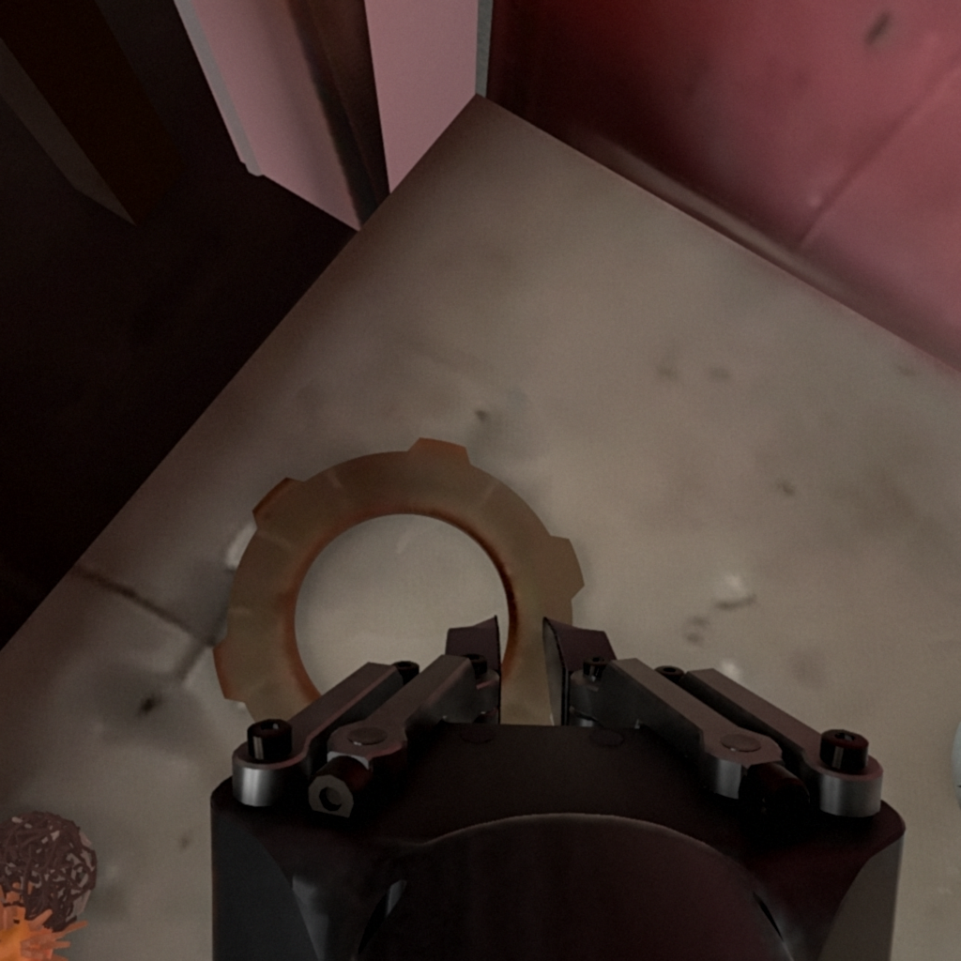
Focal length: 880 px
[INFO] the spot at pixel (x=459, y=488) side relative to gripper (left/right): left
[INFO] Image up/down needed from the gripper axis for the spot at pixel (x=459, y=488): up
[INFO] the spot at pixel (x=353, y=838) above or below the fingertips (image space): below
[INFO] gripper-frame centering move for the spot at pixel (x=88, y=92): left: 15.6 cm, then up: 16.7 cm
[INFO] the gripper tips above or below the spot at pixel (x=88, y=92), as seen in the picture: below
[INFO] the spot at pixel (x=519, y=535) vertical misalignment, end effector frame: up: 2.2 cm
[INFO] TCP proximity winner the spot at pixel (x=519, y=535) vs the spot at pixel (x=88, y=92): the spot at pixel (x=519, y=535)
